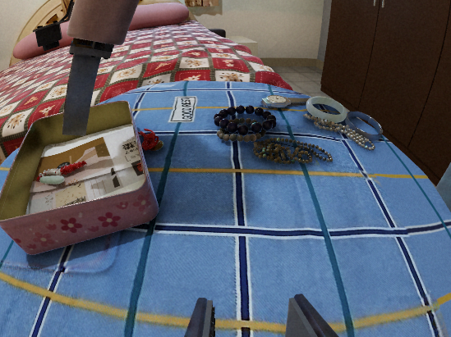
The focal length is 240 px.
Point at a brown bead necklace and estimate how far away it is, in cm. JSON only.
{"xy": [269, 147], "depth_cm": 28.1}
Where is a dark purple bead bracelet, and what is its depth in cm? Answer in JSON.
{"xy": [218, 118], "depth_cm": 31.7}
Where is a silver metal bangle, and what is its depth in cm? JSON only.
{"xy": [378, 127], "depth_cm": 33.4}
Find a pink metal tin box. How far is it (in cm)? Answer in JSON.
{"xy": [114, 210], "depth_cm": 18.2}
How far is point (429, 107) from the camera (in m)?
1.017
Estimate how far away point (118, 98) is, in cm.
43.7
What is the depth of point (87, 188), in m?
0.236
